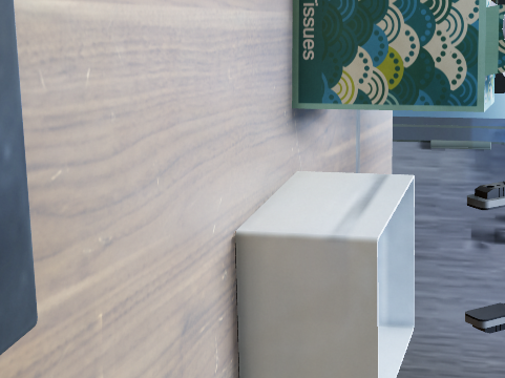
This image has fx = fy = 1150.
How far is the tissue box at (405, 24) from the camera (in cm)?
75.6
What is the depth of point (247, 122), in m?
0.669
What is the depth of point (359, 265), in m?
0.631
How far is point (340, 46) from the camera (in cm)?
76.0
